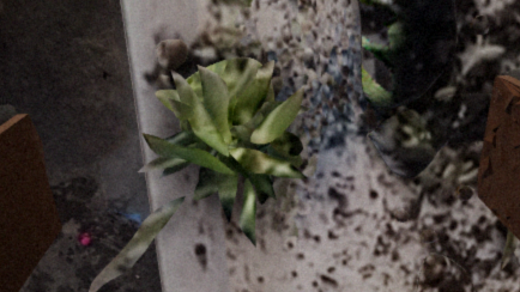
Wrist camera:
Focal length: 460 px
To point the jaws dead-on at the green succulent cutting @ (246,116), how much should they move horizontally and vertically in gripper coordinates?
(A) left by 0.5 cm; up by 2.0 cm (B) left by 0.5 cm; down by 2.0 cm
B
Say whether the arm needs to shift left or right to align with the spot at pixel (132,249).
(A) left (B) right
A
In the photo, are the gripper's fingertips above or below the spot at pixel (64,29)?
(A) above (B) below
B
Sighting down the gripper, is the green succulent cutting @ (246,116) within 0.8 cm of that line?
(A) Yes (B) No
B
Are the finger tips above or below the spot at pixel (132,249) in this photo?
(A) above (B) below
A
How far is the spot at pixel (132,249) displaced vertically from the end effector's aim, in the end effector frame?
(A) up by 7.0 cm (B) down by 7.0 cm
B
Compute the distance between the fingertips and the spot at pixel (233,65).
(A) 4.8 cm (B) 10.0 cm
B
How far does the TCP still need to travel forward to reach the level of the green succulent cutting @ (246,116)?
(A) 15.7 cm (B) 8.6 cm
B
